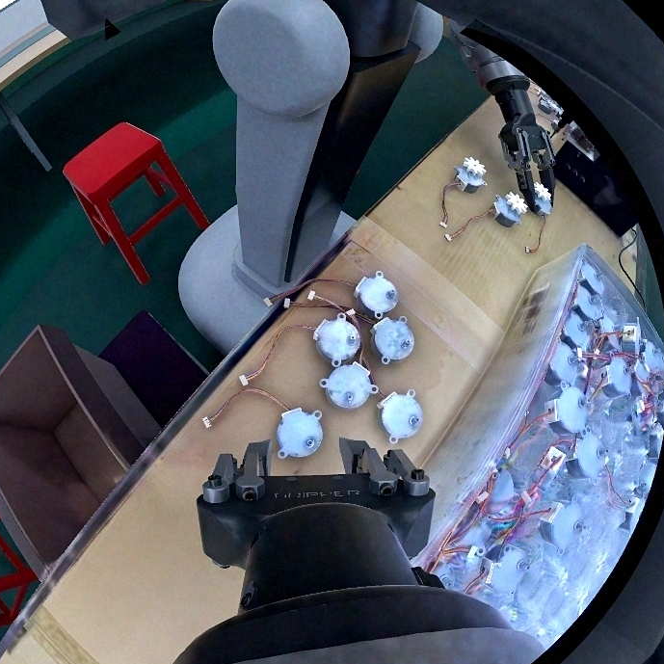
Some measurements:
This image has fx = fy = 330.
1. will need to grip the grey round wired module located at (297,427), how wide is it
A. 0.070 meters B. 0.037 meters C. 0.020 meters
B
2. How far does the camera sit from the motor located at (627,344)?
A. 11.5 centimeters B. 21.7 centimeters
B
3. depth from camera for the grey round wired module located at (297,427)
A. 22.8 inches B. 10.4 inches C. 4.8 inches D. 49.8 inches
B
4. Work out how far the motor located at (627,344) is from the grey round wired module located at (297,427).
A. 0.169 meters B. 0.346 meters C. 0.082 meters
B
